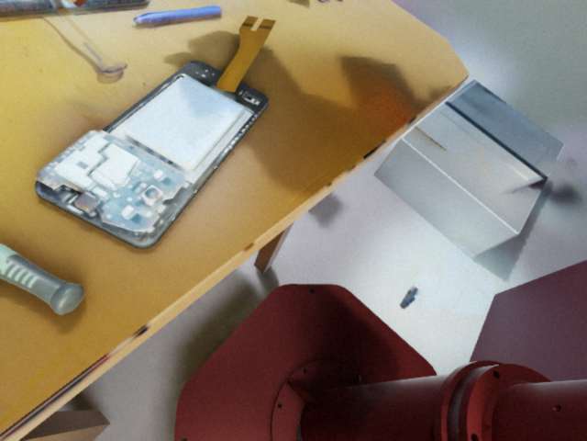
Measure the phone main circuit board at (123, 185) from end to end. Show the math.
Real span ≈ 6.6 cm
Edge pixels: (63, 151), (159, 206)
Span in the image = √((159 - 63)² + (206 - 151)²) = 111 px
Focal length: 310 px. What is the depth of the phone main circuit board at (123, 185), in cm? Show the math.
Depth = focal length · real span / span in the image = 310 · 6.6 / 111 = 18.4 cm
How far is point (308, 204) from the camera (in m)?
0.227
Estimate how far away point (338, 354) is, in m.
0.737
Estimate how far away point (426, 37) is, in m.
0.417
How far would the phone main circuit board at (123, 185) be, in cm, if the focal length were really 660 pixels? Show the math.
Depth = focal length · real span / span in the image = 660 · 6.6 / 111 = 39.2 cm
